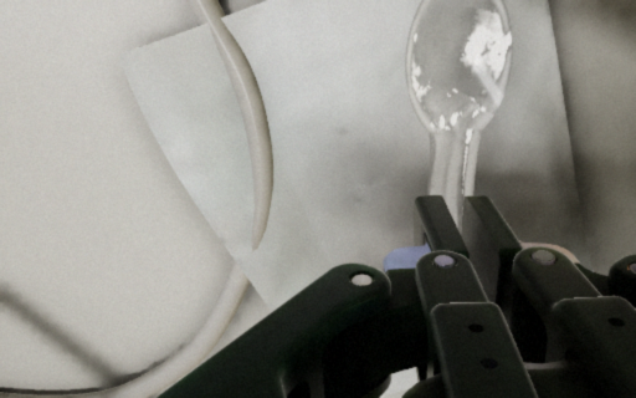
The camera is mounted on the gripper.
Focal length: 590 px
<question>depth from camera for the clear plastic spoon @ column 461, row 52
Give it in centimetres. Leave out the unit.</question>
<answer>15.1</answer>
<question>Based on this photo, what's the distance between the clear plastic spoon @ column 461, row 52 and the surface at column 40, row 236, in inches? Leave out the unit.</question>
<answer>6.1</answer>
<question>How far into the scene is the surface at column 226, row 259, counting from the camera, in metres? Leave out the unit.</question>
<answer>0.208</answer>
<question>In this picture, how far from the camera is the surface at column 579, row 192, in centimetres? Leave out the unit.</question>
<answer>19.6</answer>
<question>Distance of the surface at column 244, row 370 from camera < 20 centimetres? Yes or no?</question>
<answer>Yes.</answer>
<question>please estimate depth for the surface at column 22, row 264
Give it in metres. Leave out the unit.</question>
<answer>0.210</answer>
